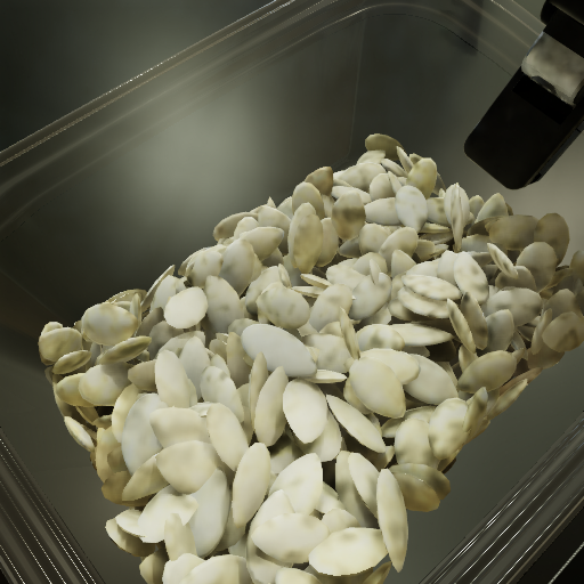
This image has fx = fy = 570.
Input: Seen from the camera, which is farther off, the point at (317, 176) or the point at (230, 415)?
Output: The point at (317, 176), it's more distant.
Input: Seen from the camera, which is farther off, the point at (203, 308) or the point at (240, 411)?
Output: The point at (203, 308), it's more distant.
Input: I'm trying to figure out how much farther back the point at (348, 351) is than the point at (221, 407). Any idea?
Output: Estimated 2.2 centimeters.
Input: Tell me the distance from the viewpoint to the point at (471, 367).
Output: About 15.1 centimeters from the camera.
